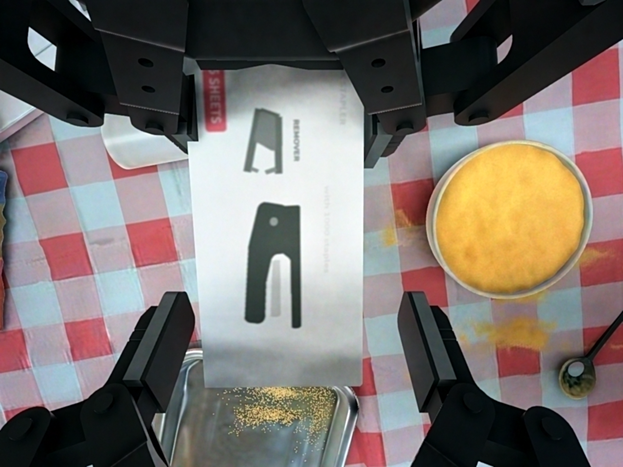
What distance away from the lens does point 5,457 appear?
0.078 m

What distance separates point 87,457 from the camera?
9.0 cm

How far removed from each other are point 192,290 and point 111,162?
0.433ft

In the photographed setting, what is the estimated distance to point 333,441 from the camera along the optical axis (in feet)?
1.014

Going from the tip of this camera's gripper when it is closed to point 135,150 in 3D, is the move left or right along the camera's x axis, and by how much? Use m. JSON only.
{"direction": "left", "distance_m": 0.125}

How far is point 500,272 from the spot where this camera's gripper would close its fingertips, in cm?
18.6

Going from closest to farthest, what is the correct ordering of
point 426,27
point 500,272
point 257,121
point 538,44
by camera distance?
1. point 538,44
2. point 257,121
3. point 500,272
4. point 426,27

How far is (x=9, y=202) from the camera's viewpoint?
0.934 feet

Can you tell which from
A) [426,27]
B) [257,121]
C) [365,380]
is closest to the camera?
[257,121]

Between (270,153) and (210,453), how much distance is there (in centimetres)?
33.4

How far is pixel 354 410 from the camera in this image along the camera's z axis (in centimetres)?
29.4

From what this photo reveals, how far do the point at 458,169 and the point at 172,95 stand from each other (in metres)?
0.209

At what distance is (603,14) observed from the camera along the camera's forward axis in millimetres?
52

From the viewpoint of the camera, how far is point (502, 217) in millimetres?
241

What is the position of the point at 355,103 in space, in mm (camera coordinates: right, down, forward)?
(14, -42, 104)

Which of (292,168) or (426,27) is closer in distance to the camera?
(292,168)

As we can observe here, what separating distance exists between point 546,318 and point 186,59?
1.155 feet

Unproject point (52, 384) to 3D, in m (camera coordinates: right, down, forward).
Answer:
(-0.248, 0.145, 0.308)

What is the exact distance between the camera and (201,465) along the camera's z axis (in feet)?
1.049

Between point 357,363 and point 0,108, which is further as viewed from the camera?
point 0,108

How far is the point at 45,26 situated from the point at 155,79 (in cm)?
4.7

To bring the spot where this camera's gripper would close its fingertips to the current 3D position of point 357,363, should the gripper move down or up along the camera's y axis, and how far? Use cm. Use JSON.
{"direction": "down", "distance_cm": 2.2}

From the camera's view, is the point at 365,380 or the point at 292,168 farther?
the point at 365,380

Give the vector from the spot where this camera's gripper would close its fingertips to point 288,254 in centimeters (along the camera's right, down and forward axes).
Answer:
(-0.2, -1.8, -2.4)

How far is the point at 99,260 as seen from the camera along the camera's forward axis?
0.293 metres

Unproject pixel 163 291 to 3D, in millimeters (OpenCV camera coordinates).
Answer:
(-136, 53, 295)

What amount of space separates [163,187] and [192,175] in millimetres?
198
